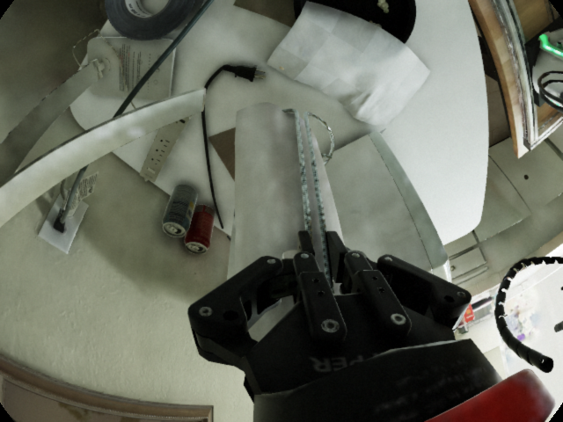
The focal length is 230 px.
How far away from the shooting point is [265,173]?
215mm

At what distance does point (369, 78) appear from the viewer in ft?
1.027

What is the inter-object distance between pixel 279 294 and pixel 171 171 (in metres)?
0.482

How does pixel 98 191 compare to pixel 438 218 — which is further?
pixel 438 218

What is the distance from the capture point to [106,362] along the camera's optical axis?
0.269 metres

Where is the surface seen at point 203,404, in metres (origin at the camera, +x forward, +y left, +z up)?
(0.373, 0.171, -0.427)

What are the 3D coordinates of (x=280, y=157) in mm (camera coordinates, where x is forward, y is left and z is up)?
(227, 1, 52)

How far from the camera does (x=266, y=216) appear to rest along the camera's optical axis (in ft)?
0.631

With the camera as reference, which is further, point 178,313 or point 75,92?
point 178,313

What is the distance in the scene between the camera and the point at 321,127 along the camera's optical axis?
0.439 meters

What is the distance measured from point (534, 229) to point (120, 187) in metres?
1.892

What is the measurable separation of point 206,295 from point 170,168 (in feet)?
1.596

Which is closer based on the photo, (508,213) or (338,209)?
(338,209)

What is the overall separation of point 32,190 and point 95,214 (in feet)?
0.993

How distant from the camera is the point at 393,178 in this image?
1.120 ft

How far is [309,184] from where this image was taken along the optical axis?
21.9 centimetres

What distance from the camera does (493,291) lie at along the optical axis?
85.8 cm

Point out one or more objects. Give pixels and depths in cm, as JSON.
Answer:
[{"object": "dark green cord", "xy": [165, 54], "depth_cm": 23.9}, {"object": "dark grey soda can", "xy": [179, 203], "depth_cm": 48.8}, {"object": "black power cord", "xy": [244, 72], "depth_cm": 33.1}, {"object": "white power strip", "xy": [153, 169], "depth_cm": 45.6}, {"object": "white paper towel", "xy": [318, 39], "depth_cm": 25.6}]
